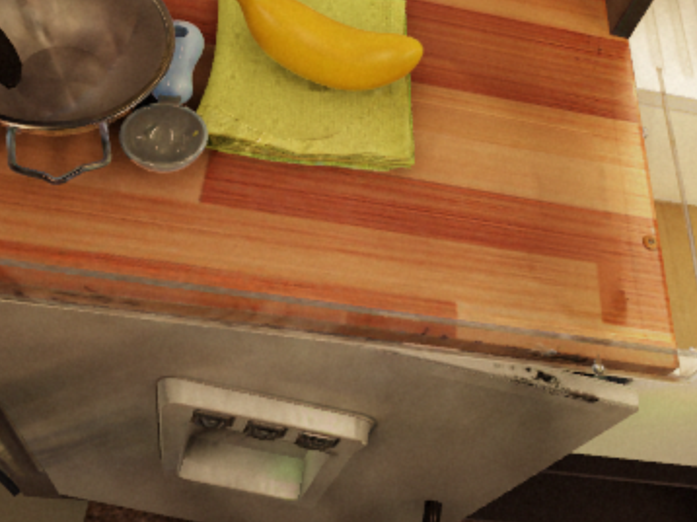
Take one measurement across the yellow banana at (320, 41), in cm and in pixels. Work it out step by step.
True size ~ 8.0 cm
Endpoints: (239, 5), (402, 77)
Apparent size = sqrt((402 - 239)**2 + (77 - 5)**2) = 178 px
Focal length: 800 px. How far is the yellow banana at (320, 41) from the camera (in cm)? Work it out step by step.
Distance = focal length * true size / apparent size = 800 * 8.0 / 178 = 36.0 cm
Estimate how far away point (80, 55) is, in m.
0.367
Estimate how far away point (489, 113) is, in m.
0.408
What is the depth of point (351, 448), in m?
0.419
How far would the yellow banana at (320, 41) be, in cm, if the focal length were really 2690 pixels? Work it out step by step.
Distance = focal length * true size / apparent size = 2690 * 8.0 / 178 = 120.9 cm
